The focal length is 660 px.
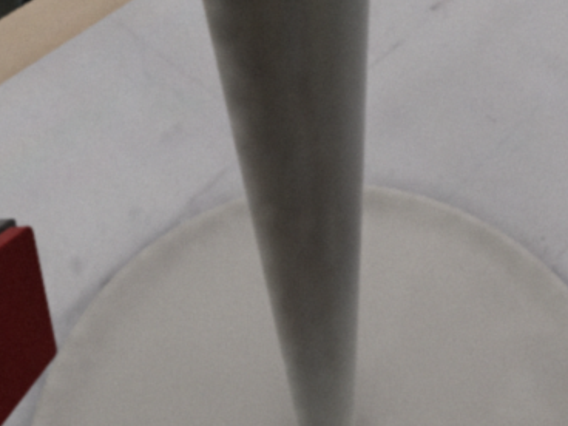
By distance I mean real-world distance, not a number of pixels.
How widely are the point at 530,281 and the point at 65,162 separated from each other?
0.695 feet

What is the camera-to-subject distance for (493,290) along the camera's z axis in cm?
24.8

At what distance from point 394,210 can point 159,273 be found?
98 millimetres

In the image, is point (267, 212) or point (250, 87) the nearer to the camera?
point (250, 87)

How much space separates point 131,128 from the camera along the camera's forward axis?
0.321 m

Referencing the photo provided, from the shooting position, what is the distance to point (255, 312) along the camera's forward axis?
0.252 m

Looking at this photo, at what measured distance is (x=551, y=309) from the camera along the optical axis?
24.1 cm

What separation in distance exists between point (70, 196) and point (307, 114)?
246 millimetres

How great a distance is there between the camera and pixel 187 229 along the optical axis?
0.272 m

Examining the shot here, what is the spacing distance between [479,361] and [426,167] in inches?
3.75

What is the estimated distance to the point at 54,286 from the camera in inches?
10.86

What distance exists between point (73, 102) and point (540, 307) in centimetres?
23.8

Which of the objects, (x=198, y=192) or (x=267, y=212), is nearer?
(x=267, y=212)

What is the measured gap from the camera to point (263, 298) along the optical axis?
25.5 cm

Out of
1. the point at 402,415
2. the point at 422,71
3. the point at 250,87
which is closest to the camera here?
the point at 250,87

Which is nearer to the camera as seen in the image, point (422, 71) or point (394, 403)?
point (394, 403)

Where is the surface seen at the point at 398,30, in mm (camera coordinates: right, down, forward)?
(60, -95, 344)

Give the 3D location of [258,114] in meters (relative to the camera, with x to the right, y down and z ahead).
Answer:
(-0.003, -0.011, 0.078)

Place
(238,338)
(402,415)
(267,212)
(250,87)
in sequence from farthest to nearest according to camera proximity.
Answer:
(238,338), (402,415), (267,212), (250,87)

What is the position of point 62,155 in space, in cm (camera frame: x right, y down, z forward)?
(-10.5, -2.7, 31.5)

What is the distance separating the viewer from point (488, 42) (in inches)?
13.15

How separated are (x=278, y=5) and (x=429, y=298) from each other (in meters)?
0.200

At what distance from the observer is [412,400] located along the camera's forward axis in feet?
0.748
